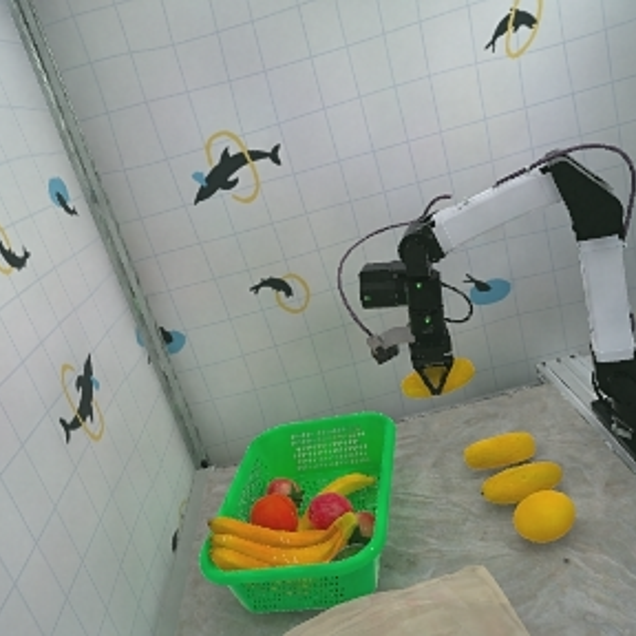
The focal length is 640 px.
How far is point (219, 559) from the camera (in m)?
0.848
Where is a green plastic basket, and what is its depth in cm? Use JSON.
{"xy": [272, 449], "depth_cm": 115.1}
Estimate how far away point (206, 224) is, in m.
1.199
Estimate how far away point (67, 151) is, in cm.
111.2
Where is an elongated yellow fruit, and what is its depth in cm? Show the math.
Pixel: (509, 442)
Opposite edges: (466, 459), (534, 442)
Span in the image = √((534 − 466)² + (459 − 442)²) = 70 px
Actual span ≈ 11.1 cm
Distance = focal length × actual span ÷ span in the image = 640 × 11.1 ÷ 70 = 101.5 cm
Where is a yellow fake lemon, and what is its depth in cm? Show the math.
Pixel: (544, 520)
Opposite edges: (516, 530), (571, 503)
Span in the image = √((571 − 516)² + (530 − 503)²) = 61 px
Actual span ≈ 8.3 cm
Distance = focal length × actual span ÷ span in the image = 640 × 8.3 ÷ 61 = 87.1 cm
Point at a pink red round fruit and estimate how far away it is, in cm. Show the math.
Pixel: (323, 502)
Opposite edges: (309, 521), (343, 497)
Span in the image = √((343 − 309)² + (521 − 497)²) = 42 px
Actual span ≈ 6.3 cm
Distance = focal length × actual span ÷ span in the image = 640 × 6.3 ÷ 42 = 96.0 cm
